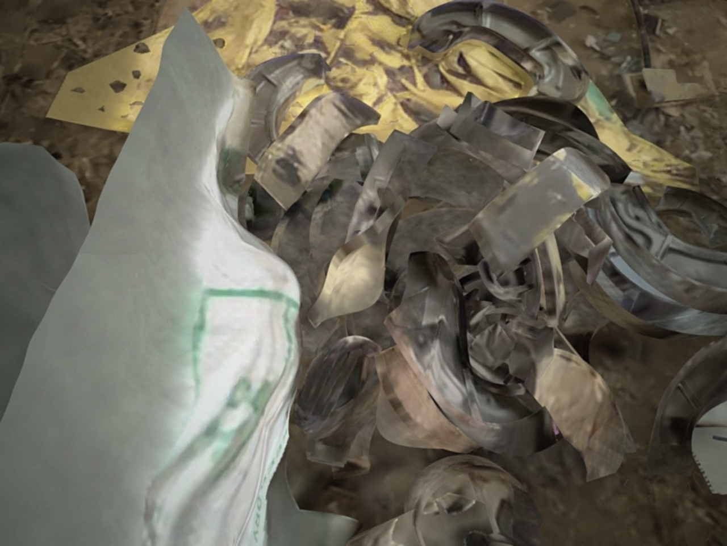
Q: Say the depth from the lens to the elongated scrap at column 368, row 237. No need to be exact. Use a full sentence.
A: From the viewpoint of this photo, the elongated scrap at column 368, row 237 is 32 cm away.
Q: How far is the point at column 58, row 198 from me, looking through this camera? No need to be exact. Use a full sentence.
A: The point at column 58, row 198 is at a depth of 40 cm.
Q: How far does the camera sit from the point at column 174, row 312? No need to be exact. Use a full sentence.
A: Seen from the camera, the point at column 174, row 312 lies at a depth of 34 cm.
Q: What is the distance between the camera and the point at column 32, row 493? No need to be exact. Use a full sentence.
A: The camera's distance to the point at column 32, row 493 comes out to 28 cm.
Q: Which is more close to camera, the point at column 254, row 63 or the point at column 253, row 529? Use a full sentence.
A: In the depth comparison of the point at column 254, row 63 and the point at column 253, row 529, the closer one is the point at column 253, row 529.
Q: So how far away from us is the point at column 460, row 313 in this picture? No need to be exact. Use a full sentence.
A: The photo places the point at column 460, row 313 at a depth of 38 cm.
